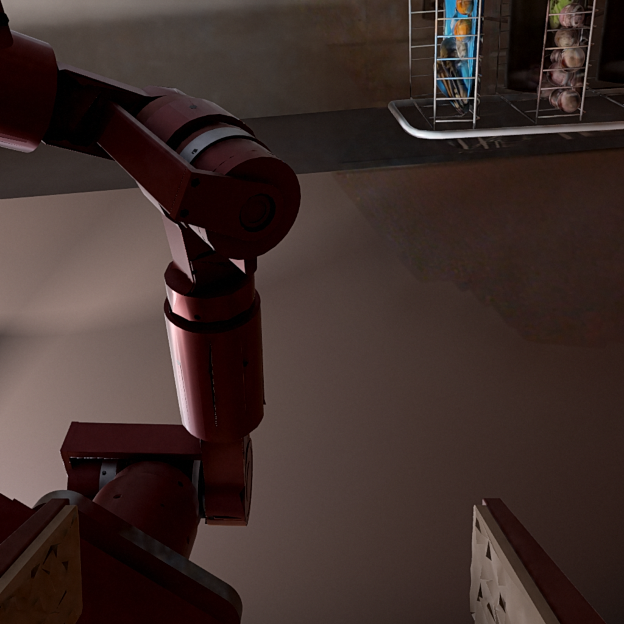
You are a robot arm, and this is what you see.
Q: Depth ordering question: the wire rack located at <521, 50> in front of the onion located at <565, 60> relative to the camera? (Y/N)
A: N
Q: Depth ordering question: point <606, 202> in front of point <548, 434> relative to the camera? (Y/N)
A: Y
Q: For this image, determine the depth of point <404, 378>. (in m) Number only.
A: 1.45
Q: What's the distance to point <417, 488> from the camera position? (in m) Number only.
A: 1.59
